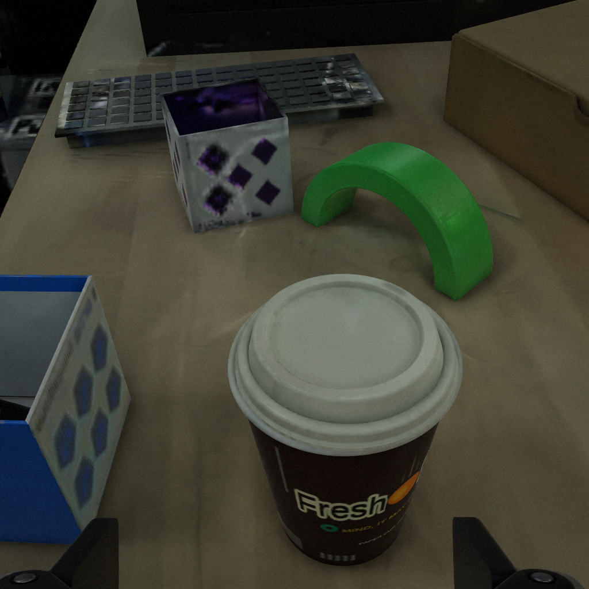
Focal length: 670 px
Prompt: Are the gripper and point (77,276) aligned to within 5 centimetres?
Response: No.

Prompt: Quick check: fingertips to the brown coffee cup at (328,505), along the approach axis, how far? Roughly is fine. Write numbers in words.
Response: Seven centimetres.

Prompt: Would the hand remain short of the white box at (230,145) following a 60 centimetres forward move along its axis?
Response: No.

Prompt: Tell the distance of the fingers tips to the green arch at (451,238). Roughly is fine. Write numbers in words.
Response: Twenty-seven centimetres.

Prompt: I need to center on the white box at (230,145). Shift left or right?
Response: Left.

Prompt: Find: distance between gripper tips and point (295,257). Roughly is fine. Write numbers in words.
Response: Thirty-one centimetres.

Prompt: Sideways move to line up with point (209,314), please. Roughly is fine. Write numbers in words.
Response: Left five centimetres.

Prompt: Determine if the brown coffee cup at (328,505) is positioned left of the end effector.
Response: No.

